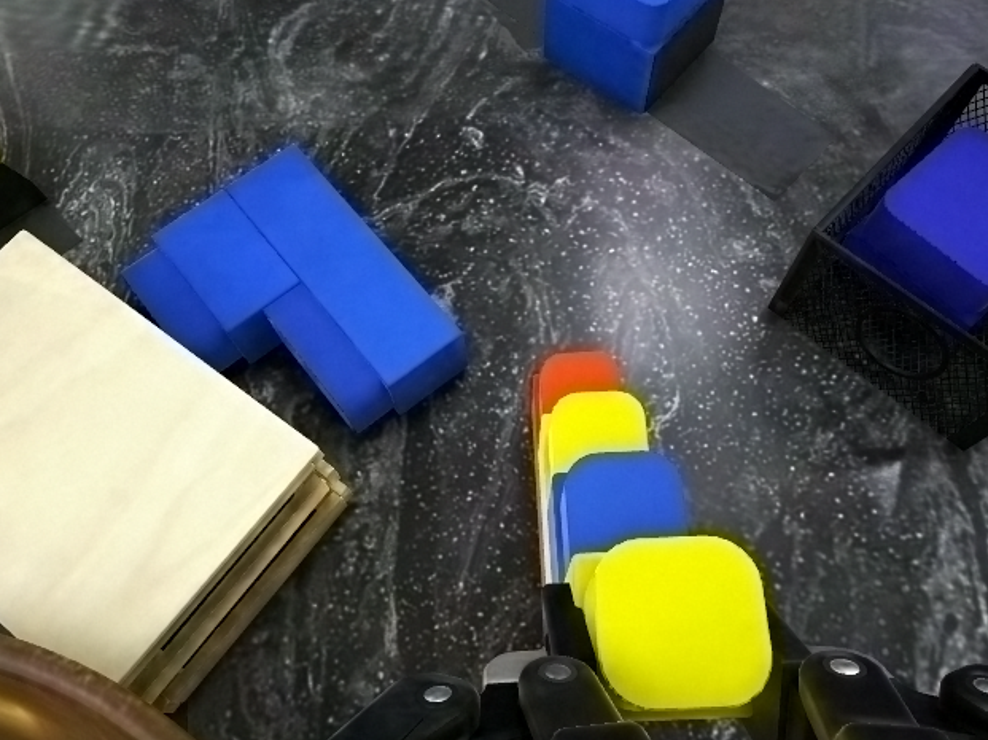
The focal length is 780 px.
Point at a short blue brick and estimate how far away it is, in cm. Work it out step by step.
Location: (191, 276)
Edge pixels: (165, 226), (269, 351)
Size in the image = sqrt((269 - 165)^2 + (351 - 226)^2) = 163 px
True size: about 7.0 cm
Distance from the camera = focal length * true size / size in the image = 780 * 7.0 / 163 = 33.5 cm
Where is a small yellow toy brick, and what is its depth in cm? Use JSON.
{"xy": [689, 662], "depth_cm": 12.6}
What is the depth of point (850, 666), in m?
0.118
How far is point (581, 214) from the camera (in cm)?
37.3
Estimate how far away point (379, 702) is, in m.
0.112
